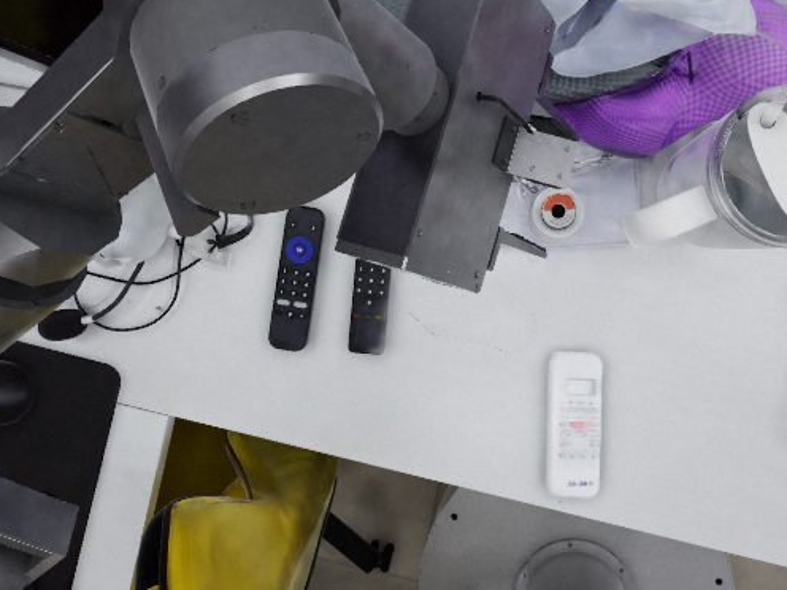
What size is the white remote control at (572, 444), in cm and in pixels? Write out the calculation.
True size ≈ 13.6 cm
Endpoints: (571, 496), (575, 352)
Apparent size = sqrt((575 - 571)^2 + (496 - 352)^2) = 144 px
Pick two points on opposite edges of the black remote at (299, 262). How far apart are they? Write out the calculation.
True size ≈ 14.1 cm
Endpoints: (286, 350), (308, 206)
Apparent size = sqrt((308 - 286)^2 + (350 - 206)^2) = 146 px
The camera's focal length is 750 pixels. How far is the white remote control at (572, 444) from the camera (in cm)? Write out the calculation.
Depth = focal length * true size / apparent size = 750 * 13.6 / 144 = 70.8 cm
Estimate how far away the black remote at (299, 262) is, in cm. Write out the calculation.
Depth = focal length * true size / apparent size = 750 * 14.1 / 146 = 72.4 cm
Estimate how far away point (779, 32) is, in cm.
59.9
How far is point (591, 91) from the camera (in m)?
0.639
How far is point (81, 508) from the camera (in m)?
0.752
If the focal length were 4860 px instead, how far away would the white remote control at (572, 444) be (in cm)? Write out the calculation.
Depth = focal length * true size / apparent size = 4860 * 13.6 / 144 = 459.0 cm
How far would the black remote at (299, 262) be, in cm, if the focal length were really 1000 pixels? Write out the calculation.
Depth = focal length * true size / apparent size = 1000 * 14.1 / 146 = 96.6 cm
